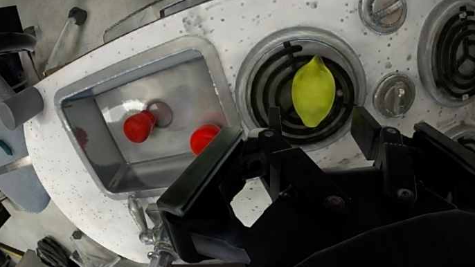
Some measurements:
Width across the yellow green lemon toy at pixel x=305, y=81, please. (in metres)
That'd be about 0.041 m.
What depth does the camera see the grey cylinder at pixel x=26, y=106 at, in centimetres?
I'd say 24.1 cm.
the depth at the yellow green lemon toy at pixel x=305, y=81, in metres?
Estimated at 0.200 m.
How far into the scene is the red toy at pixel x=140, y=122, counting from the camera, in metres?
Roughly 0.307 m.
